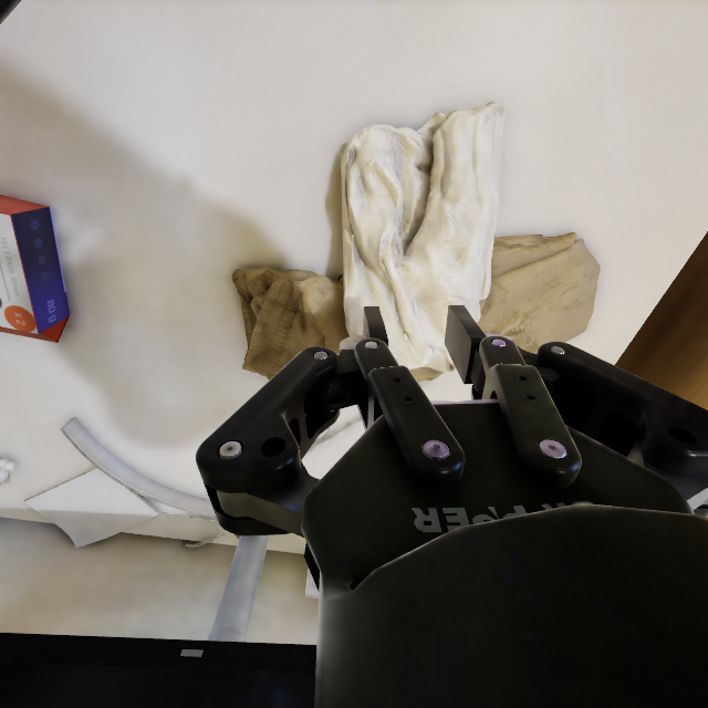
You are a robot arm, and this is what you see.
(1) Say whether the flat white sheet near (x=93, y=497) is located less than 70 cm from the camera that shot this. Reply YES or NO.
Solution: YES.
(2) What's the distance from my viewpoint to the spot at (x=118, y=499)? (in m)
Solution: Roughly 0.501 m.
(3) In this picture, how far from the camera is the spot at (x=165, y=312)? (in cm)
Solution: Roughly 35.9 cm.
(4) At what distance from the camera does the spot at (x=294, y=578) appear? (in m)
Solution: Roughly 0.560 m.
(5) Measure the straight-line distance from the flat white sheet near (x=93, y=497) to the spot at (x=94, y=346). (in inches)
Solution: Roughly 10.2 in.
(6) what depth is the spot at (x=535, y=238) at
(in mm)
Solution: Roughly 312 mm.
